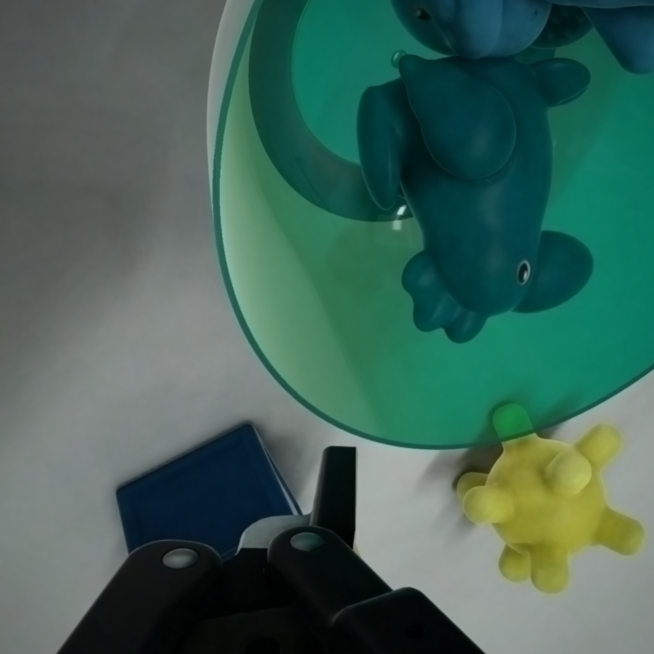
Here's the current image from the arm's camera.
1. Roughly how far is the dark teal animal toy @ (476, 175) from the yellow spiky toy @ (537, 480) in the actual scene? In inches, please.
roughly 6.0 inches
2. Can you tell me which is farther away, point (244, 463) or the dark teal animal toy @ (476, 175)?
point (244, 463)
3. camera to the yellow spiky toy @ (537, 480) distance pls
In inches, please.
roughly 11.7 inches
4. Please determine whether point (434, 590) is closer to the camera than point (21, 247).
no
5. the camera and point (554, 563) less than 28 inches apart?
yes
